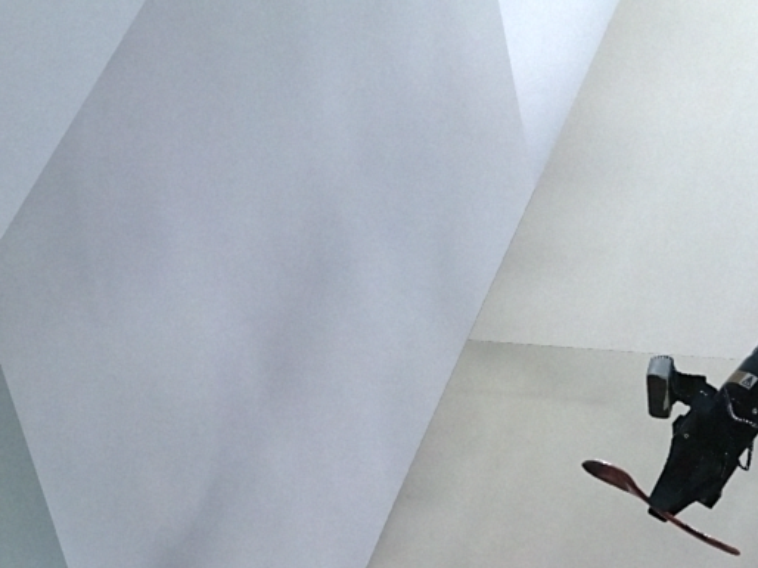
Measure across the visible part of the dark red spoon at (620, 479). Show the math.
True size: about 6.4 cm
Edge pixels: (584, 460), (641, 490)
Size in pixels = sqrt((641 - 584)^2 + (490 - 460)^2) = 64 px
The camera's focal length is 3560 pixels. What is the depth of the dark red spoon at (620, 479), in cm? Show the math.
Distance = focal length * true size / size in pixels = 3560 * 6.4 / 64 = 356.0 cm
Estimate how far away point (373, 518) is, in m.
4.11
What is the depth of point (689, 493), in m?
3.39
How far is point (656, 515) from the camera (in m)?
3.38
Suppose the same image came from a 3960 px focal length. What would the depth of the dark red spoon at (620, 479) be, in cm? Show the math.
Distance = focal length * true size / size in pixels = 3960 * 6.4 / 64 = 396.0 cm
